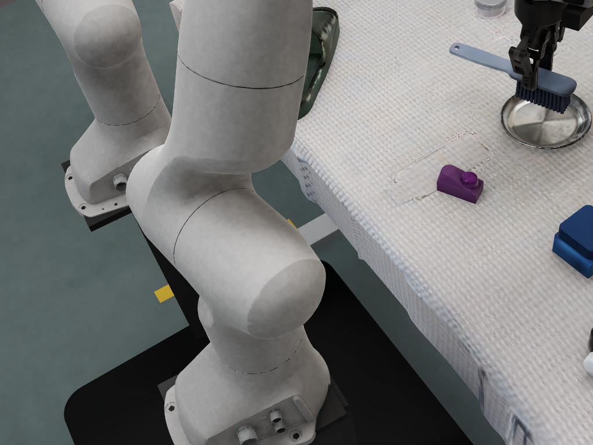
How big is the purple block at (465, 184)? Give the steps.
True size ≈ 7.0 cm
Endpoints: (439, 175), (482, 191)
Size in pixels = √((482 - 439)² + (191 - 175)²) = 46 px
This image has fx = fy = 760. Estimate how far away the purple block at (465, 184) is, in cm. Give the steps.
Depth = focal length × true size / size in pixels = 760 × 7.0 / 46 = 115.7 cm
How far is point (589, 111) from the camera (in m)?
1.23
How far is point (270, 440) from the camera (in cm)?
96.5
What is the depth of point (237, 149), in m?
0.64
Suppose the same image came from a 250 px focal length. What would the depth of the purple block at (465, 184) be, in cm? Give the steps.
Depth = focal length × true size / size in pixels = 250 × 7.0 / 46 = 38.0 cm
